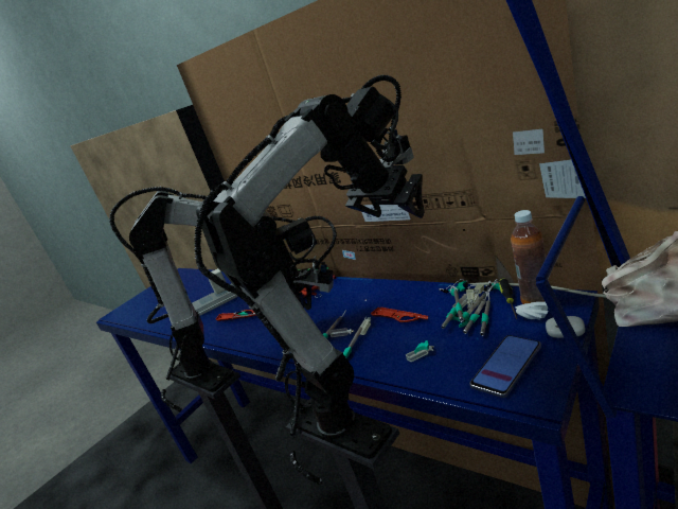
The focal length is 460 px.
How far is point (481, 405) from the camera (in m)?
0.80
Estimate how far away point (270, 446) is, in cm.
192.8
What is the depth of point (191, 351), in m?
1.08
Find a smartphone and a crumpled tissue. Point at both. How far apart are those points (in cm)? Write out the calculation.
Smartphone: pixel (494, 374), depth ≈ 83.8 cm
Crumpled tissue: pixel (524, 312), depth ≈ 95.6 cm
Gap in the image plane ≈ 14.2 cm
Depth gap = 95.6 - 83.8 = 11.8 cm
Straight-line distance = √(gap in the image plane² + depth gap²) = √(14.2² + 11.8²) = 18.5 cm
